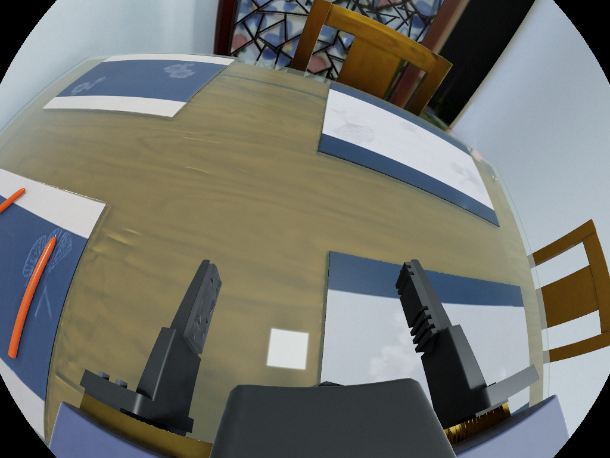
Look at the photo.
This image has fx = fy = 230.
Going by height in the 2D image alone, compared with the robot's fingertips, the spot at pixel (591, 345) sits lower.
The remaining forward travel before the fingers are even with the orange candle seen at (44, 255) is 3.0 cm.
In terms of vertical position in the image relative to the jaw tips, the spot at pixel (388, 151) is further up.
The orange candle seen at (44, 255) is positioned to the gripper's left.
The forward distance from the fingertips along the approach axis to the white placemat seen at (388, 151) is 33.6 cm.
